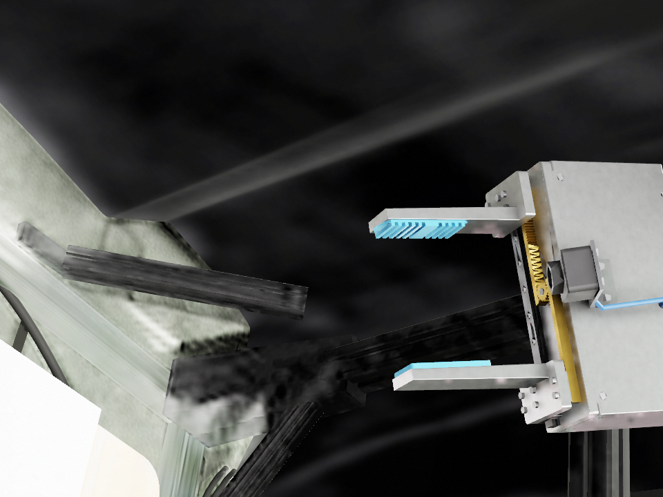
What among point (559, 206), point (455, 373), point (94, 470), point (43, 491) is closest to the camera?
point (455, 373)

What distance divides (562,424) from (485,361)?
0.203 ft

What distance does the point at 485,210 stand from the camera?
78.9 centimetres

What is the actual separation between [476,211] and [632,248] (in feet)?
0.306

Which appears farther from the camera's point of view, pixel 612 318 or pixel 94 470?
pixel 94 470

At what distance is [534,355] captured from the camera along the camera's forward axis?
799 millimetres

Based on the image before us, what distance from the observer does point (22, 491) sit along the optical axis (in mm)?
1021

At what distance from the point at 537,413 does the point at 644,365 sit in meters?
0.063

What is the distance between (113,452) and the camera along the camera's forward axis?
114.1 cm

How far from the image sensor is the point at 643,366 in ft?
2.569

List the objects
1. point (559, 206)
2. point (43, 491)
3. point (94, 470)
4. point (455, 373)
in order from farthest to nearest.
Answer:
point (94, 470) > point (43, 491) > point (559, 206) > point (455, 373)

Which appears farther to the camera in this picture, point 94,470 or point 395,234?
point 94,470

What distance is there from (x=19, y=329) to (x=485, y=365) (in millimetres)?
1453

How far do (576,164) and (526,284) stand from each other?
0.073 meters

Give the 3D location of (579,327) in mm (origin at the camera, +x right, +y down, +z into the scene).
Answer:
(132, 42, 775)

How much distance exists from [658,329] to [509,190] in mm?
111

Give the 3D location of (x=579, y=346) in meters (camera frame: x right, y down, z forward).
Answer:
(0.131, 0.052, 0.771)

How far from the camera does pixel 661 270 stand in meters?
0.810

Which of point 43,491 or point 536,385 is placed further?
point 43,491

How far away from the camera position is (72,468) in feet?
3.504

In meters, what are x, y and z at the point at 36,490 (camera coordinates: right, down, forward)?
(-0.207, 0.170, 1.032)

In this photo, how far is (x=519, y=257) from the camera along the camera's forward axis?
0.813 meters

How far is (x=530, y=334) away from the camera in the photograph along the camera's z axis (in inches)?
31.59
